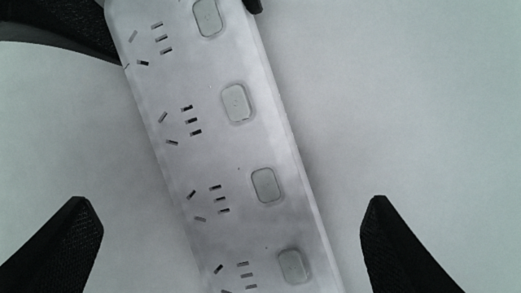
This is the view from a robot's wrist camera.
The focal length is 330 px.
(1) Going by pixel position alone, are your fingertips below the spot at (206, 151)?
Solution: Yes
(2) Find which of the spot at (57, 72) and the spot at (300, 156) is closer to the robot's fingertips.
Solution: The spot at (300, 156)
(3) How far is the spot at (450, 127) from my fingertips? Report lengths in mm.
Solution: 117 mm
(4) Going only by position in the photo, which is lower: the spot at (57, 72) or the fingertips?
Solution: The fingertips
